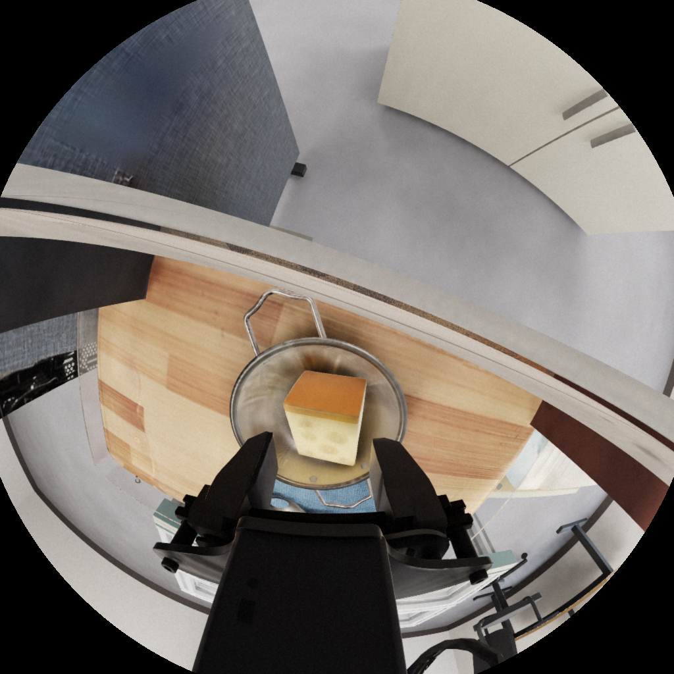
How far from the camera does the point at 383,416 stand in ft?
0.467

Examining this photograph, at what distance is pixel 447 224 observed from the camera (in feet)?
1.969

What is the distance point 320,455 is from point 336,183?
64.8 cm

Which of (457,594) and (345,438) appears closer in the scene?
(345,438)

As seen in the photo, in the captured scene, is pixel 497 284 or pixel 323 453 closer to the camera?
pixel 323 453

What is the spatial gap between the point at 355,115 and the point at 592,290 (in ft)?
3.554

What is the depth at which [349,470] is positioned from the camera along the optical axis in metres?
0.142

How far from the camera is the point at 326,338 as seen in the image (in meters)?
0.116

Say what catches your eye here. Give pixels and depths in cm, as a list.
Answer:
- cheese wedge (337, 423): 11.5 cm

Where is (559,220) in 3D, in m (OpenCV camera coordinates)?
(0.794, -0.416, 0.575)

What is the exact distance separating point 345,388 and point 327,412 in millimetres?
20

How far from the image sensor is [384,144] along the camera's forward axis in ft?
1.807

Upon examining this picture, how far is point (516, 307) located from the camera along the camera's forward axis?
2.123 feet

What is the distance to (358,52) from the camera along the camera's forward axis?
45.6 cm

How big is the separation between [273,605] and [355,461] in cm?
12.8

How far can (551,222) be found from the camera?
579 millimetres

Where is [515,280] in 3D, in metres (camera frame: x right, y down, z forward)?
(0.551, -0.174, 0.629)

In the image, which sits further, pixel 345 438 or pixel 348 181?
pixel 348 181
